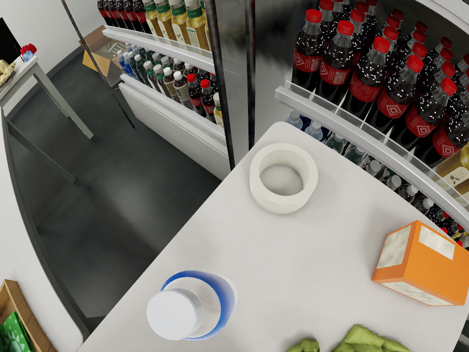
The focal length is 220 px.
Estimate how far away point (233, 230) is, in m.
0.339
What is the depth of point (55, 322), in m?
0.264
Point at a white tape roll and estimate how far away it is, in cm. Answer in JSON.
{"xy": [281, 206], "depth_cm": 31.1}
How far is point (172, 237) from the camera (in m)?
1.086
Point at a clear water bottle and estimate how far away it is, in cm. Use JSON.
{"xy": [192, 312], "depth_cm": 10.9}
